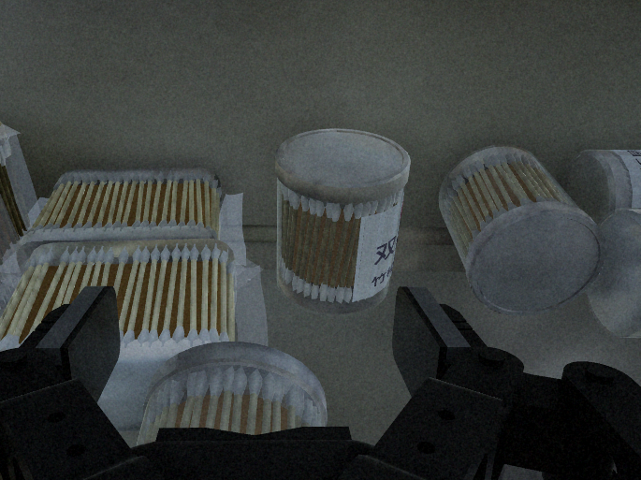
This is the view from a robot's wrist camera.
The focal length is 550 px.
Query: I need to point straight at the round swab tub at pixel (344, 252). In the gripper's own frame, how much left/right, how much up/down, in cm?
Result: right by 3.7 and down by 1.1
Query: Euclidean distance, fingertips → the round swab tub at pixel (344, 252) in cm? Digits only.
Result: 9.3
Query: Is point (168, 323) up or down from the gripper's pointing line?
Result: down
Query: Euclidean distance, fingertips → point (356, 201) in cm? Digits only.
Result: 8.7
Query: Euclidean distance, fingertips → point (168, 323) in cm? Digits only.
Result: 6.1
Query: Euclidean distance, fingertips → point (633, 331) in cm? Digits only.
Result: 17.7
